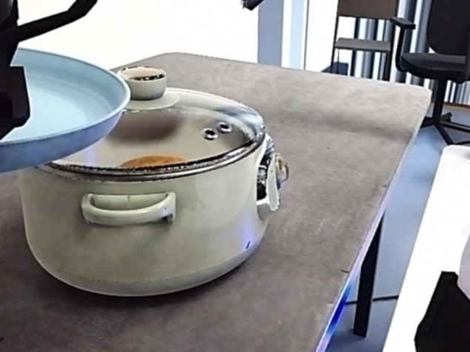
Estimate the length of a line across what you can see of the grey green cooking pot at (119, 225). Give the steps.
Real span ≈ 23.7 cm
Opposite edges: (27, 241), (279, 200)
Apparent span = √((279 - 27)² + (241 - 200)²) = 255 px
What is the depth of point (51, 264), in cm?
44.8
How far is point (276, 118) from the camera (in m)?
0.973
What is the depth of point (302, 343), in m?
0.433
